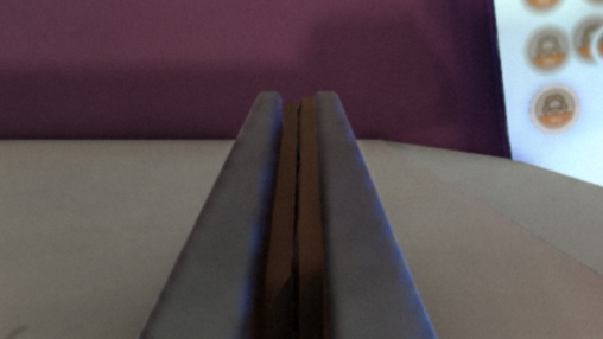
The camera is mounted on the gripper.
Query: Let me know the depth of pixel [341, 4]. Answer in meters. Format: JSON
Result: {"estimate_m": 0.353}
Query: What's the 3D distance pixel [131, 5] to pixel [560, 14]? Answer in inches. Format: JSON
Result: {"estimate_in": 11.6}
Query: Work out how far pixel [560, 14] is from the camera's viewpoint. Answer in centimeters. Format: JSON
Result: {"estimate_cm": 31.7}
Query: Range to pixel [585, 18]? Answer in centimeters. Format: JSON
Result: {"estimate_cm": 31.7}
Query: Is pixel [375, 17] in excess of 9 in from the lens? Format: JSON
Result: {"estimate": true}
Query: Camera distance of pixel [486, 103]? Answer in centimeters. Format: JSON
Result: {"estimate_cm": 36.2}
